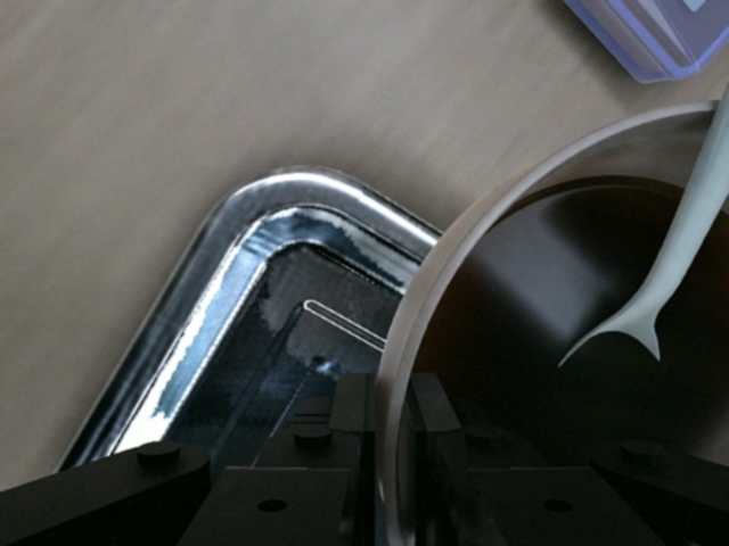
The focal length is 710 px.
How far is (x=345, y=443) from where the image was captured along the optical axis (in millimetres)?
90

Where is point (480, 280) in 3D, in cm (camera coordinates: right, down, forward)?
(2.4, 0.2, 14.9)

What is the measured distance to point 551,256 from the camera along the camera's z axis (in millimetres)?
152

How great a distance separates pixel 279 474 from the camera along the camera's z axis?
0.219 feet

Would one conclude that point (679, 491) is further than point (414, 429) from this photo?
No

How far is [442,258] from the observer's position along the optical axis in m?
0.12

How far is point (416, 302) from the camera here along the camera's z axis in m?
0.12

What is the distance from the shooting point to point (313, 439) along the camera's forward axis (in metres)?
0.09

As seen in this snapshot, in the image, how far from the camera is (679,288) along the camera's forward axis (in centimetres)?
15.8

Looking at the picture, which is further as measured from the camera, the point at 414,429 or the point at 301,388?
the point at 301,388

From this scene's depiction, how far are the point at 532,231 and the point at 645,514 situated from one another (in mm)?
81

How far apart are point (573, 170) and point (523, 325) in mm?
34

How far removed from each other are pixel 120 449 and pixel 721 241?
0.18 meters

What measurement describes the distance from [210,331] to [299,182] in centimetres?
5.5

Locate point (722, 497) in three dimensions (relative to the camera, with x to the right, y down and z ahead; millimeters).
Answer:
(37, 23, 74)

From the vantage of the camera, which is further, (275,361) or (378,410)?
(275,361)

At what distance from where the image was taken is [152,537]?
0.260ft
